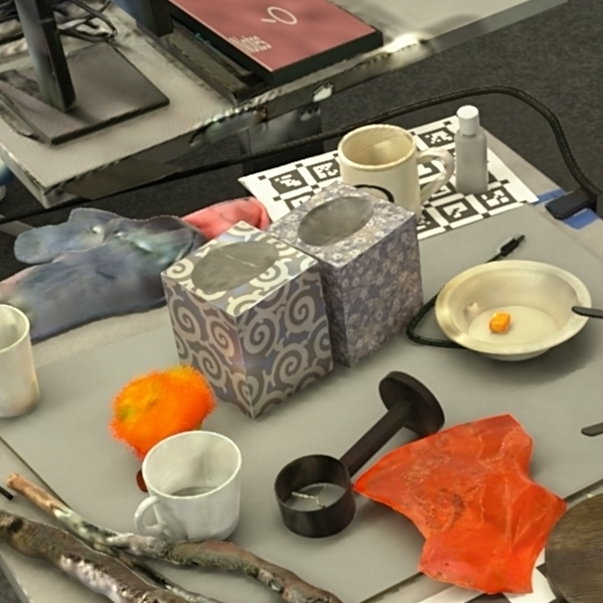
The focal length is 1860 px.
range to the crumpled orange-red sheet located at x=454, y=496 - 1.7m
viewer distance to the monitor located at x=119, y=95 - 2.3m
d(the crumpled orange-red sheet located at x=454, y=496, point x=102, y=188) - 0.7m
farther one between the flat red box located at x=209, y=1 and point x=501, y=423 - the flat red box located at x=209, y=1
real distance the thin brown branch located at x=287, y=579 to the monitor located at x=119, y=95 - 0.9m
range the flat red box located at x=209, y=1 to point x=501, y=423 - 0.9m
